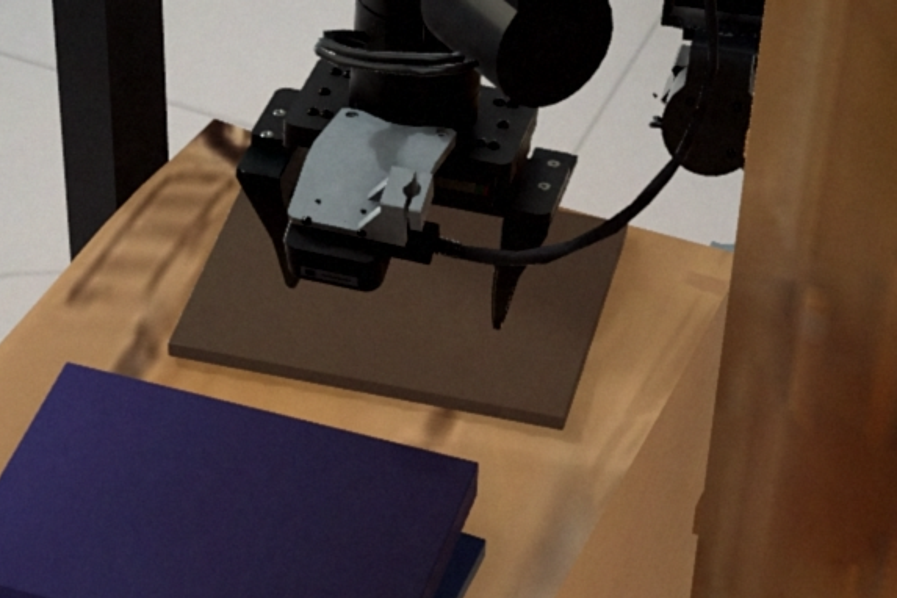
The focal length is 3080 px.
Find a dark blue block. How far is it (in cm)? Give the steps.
Pixel: (263, 578)
Edge pixels: (0, 477), (436, 591)
Size in pixels = sqrt((436 - 0)**2 + (591 - 477)**2) = 451 px
Physical size ~ 20.4 cm
Distance = focal length * physical size / size in pixels = 3080 * 20.4 / 451 = 139.3 cm
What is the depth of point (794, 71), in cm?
135.2
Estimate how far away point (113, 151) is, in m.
1.688
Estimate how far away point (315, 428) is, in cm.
140.2
